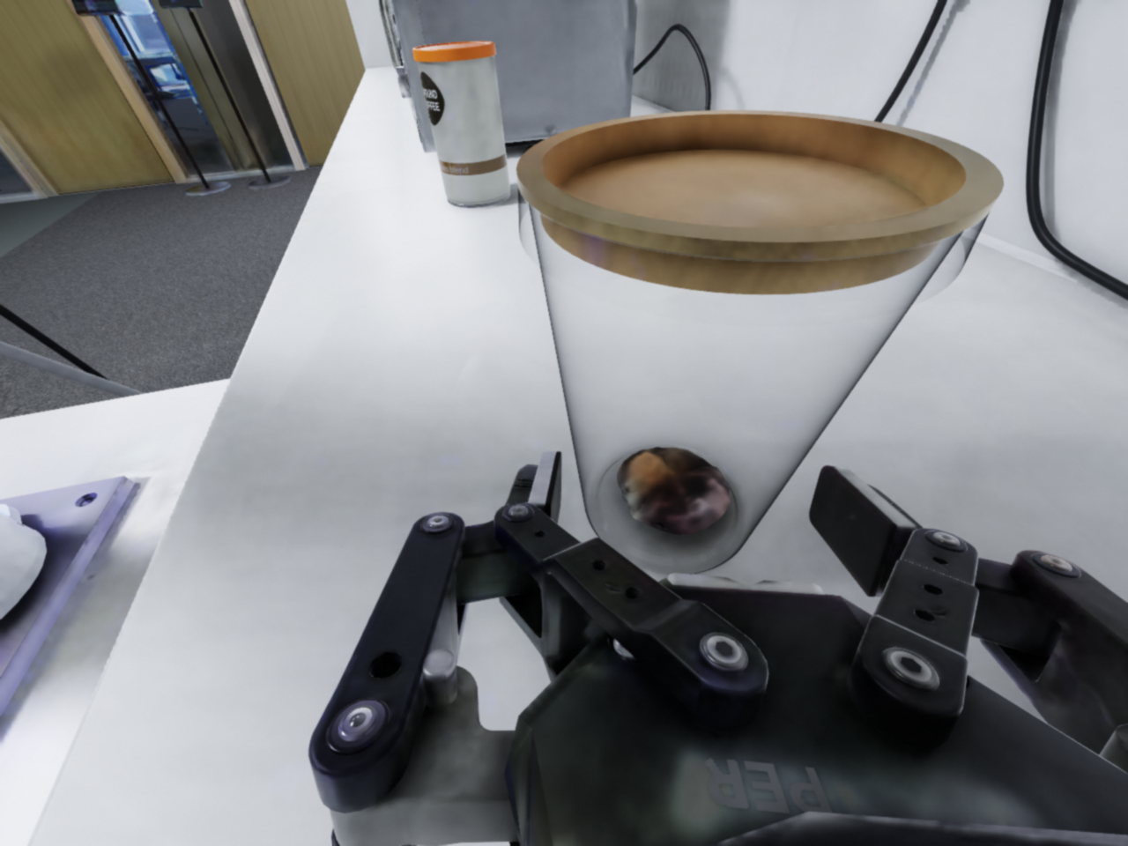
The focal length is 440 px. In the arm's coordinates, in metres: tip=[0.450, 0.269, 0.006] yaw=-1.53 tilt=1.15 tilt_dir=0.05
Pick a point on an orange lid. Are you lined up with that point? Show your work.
Orange lid: at (449, 54)
Going straight down, the gripper lands at: (669, 511)
Offset right in the picture ≈ -0.167 m
Offset up in the picture ≈ 0.384 m
Picture right, in the arm's axes = (cos(yaw), sin(yaw)) = (cos(-1.53), sin(-1.53)) = (0.041, -0.999)
Picture up, in the arm's axes = (-sin(yaw), cos(yaw)) = (0.999, 0.041)
Move = offset right * picture right + offset up * picture up = -0.167 * (0.041, -0.999) + 0.384 * (0.999, 0.041) = (0.377, 0.183) m
New position = tip + move = (0.450, 0.269) + (0.377, 0.183) = (0.827, 0.452) m
Length of the move = sqrt(0.377^2 + 0.183^2) = 0.419 m
Lined up (within 0.02 m)? 0.419 >= 0.02, so no
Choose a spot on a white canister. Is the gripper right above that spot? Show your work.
White canister: at (463, 111)
Going straight down, the gripper lands at: (669, 511)
Offset right in the picture ≈ -0.164 m
Offset up in the picture ≈ 0.387 m
Picture right, in the arm's axes = (cos(yaw), sin(yaw)) = (cos(-1.53), sin(-1.53)) = (0.041, -0.999)
Picture up, in the arm's axes = (-sin(yaw), cos(yaw)) = (0.999, 0.041)
Move = offset right * picture right + offset up * picture up = -0.164 * (0.041, -0.999) + 0.387 * (0.999, 0.041) = (0.380, 0.180) m
New position = tip + move = (0.450, 0.269) + (0.380, 0.180) = (0.830, 0.449) m
Length of the move = sqrt(0.380^2 + 0.180^2) = 0.420 m
Lined up (within 0.02 m)? 0.420 >= 0.02, so no
